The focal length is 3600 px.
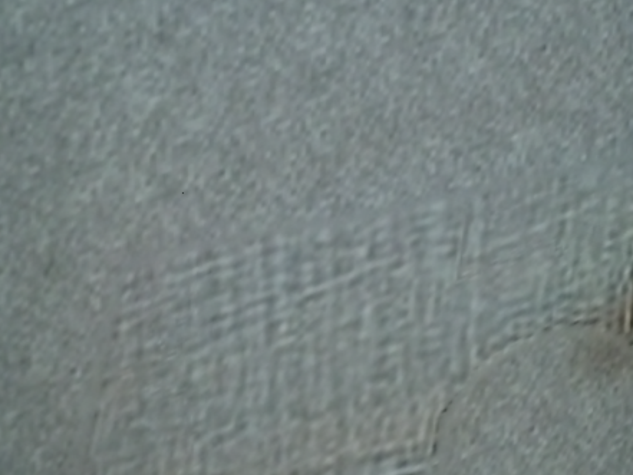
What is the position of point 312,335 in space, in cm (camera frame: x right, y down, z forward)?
(-0.1, 2.4, 90.2)

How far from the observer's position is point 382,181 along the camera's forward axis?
2.951ft

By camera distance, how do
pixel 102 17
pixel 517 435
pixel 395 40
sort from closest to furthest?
pixel 102 17 < pixel 395 40 < pixel 517 435

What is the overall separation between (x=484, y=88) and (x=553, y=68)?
25 mm

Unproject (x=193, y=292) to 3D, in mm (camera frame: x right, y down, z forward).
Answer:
(-30, 13, 868)

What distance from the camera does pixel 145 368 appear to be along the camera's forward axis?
0.867 metres

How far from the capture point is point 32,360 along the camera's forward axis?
841 mm

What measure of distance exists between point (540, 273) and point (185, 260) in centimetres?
12.9

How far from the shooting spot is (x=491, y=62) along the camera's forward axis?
0.911 m

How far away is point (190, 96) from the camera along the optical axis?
33.23 inches

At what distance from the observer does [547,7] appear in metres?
0.918

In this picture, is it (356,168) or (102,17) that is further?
(356,168)

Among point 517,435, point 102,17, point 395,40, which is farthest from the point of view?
point 517,435

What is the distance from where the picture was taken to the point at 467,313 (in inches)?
37.00

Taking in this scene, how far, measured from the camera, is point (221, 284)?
87.4 cm

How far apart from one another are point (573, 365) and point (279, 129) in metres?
0.148

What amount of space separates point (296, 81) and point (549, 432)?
0.162 m

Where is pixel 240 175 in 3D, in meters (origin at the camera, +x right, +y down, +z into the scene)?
(-0.018, -0.015, 0.865)

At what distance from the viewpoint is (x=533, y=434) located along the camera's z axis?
97.7cm

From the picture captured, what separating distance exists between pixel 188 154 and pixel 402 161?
2.87 inches

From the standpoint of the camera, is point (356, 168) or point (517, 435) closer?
point (356, 168)

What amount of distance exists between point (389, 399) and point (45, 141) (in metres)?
0.153

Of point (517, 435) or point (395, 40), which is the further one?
point (517, 435)
